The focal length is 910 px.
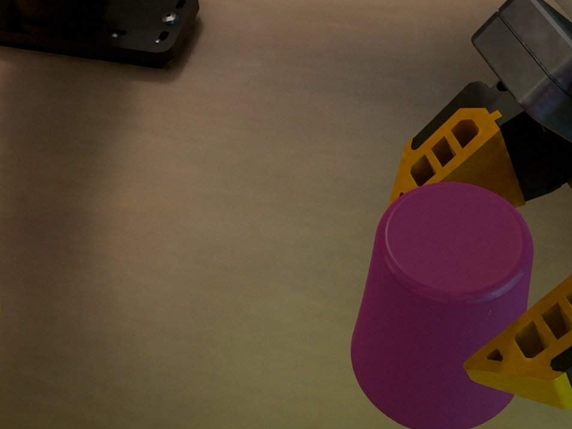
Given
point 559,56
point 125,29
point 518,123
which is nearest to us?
point 559,56

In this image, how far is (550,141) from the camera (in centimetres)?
36.2

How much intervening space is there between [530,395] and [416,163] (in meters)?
0.101

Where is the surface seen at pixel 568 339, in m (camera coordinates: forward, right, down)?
(0.300, 0.094, 0.042)

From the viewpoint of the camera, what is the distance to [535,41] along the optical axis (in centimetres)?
27.2

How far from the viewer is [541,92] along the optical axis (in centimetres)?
26.7

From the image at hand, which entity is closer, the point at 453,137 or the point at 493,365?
the point at 493,365

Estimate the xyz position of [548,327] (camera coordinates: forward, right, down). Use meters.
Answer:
(0.306, 0.089, 0.038)

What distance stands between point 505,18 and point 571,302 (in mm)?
99

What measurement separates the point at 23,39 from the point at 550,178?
16.59 inches

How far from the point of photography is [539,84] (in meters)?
0.267

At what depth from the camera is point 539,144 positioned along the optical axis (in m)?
0.360

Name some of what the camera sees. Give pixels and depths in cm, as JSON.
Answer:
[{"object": "purple plastic cup", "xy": [467, 244], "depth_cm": 32.3}]

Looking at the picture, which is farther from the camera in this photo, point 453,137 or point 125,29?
point 125,29

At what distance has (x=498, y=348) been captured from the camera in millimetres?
317

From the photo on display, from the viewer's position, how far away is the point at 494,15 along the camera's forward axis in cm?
28.6

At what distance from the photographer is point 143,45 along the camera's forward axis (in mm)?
633

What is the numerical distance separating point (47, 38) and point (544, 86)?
46.2 centimetres
